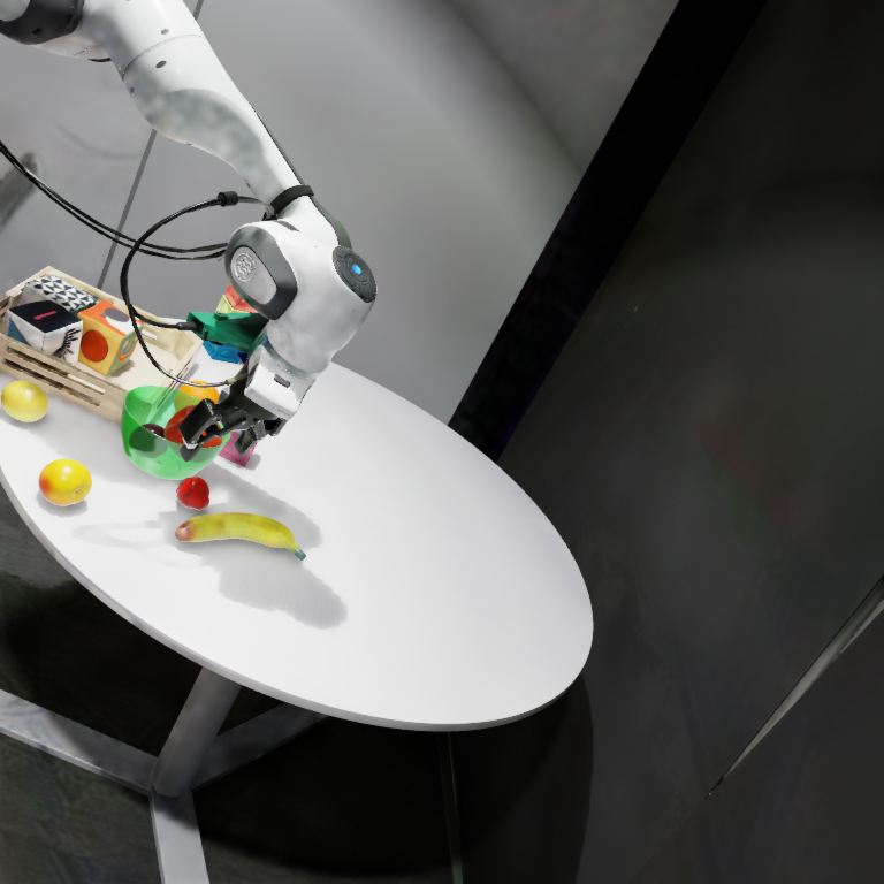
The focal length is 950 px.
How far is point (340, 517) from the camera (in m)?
1.48
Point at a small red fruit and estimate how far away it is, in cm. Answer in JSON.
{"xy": [199, 489], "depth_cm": 128.5}
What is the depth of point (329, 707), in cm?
110.9
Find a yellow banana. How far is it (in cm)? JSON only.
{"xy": [242, 527], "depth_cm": 128.0}
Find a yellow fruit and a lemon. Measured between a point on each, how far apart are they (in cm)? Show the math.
Yellow fruit: at (77, 481), depth ≈ 116.2 cm
Lemon: at (30, 406), depth ≈ 126.7 cm
Offset across the image ≈ 14.0 cm
Depth offset = 126.7 − 116.2 = 10.5 cm
Total distance = √(offset across the image² + depth offset²) = √(14.0² + 10.5²) = 17.5 cm
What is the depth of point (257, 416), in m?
1.18
